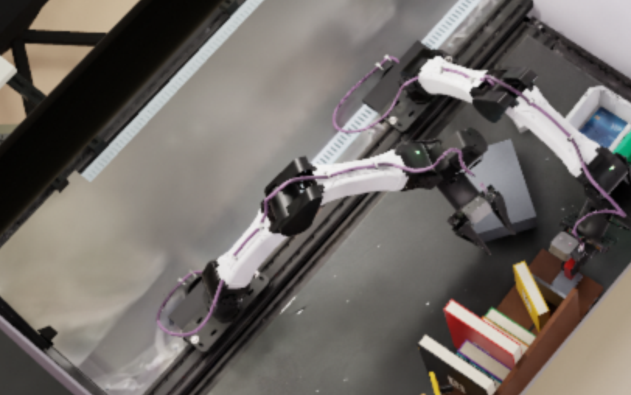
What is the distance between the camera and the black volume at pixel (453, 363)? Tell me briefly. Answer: About 273cm.
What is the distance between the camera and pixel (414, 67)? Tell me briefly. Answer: About 306cm.
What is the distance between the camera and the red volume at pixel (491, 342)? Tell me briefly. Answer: About 274cm.
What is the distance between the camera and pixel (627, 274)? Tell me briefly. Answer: About 202cm.
